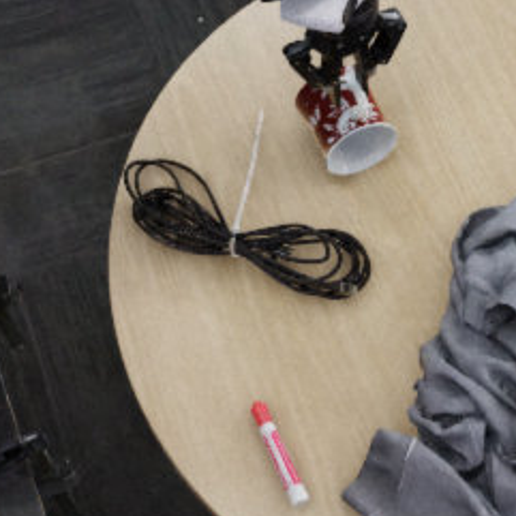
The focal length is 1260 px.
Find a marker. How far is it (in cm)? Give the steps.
Location: (292, 478)
Edge pixels: (265, 424), (302, 505)
Span in the image = sqrt((302 - 265)^2 + (505 - 424)^2) = 89 px
True span: about 9.3 cm
Distance from the camera = focal length * true span / span in the image = 1260 * 9.3 / 89 = 131.7 cm
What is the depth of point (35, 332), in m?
2.22
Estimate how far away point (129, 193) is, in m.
1.44
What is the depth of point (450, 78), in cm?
156.4
